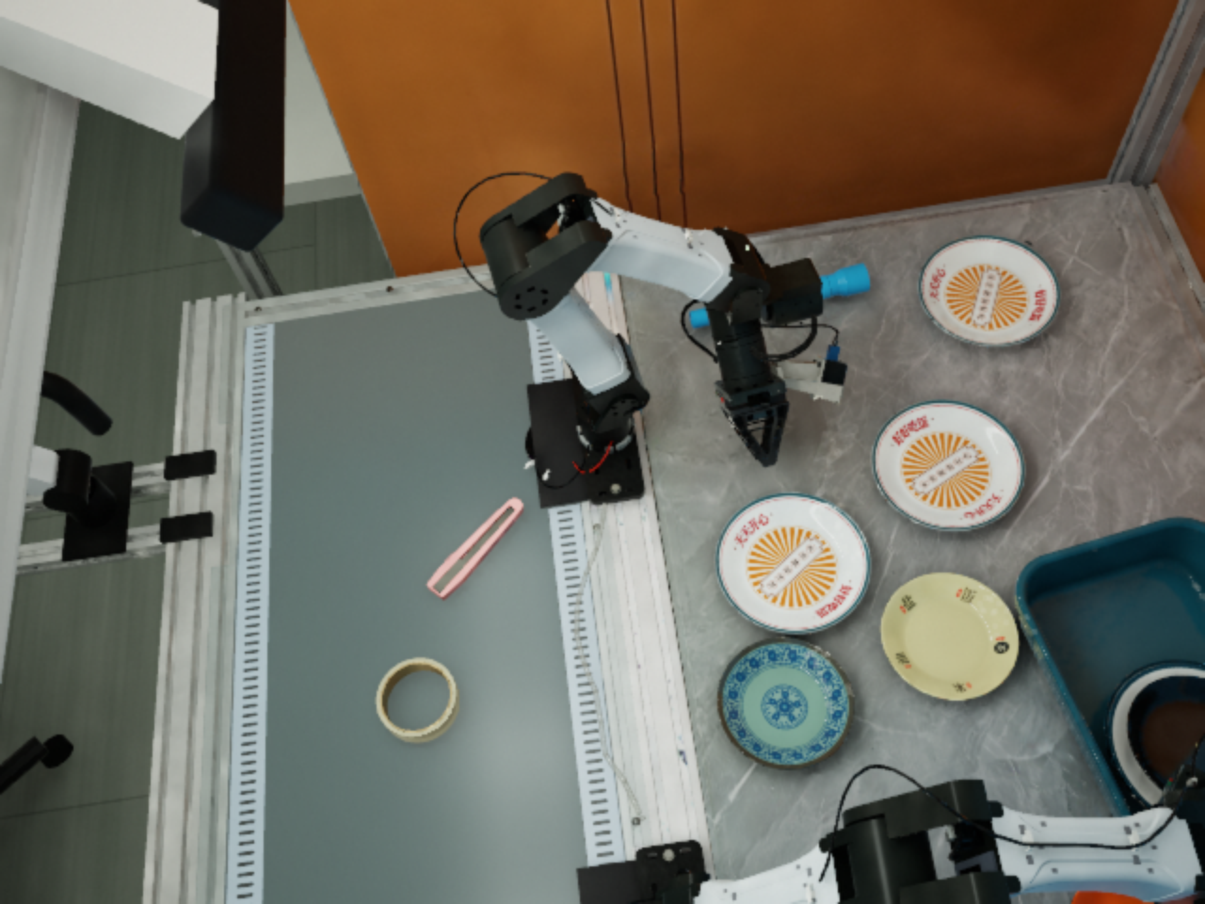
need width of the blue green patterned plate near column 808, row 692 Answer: It's about 0.15 metres across.
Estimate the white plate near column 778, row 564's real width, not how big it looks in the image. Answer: roughly 0.18 metres
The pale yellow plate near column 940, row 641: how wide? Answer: About 0.15 metres, judging by the image.
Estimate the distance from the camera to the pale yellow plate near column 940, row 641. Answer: It's 1.33 metres away.
